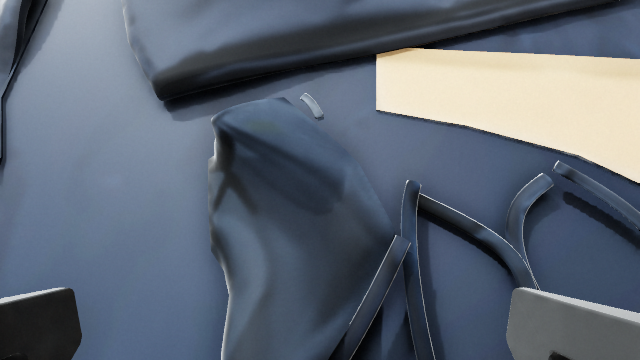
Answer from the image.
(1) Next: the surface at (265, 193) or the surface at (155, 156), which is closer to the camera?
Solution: The surface at (265, 193)
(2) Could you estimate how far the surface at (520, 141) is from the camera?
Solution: 162 mm
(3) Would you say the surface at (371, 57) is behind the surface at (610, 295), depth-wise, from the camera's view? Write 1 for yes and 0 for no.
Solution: 1
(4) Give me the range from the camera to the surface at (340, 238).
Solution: 139 mm
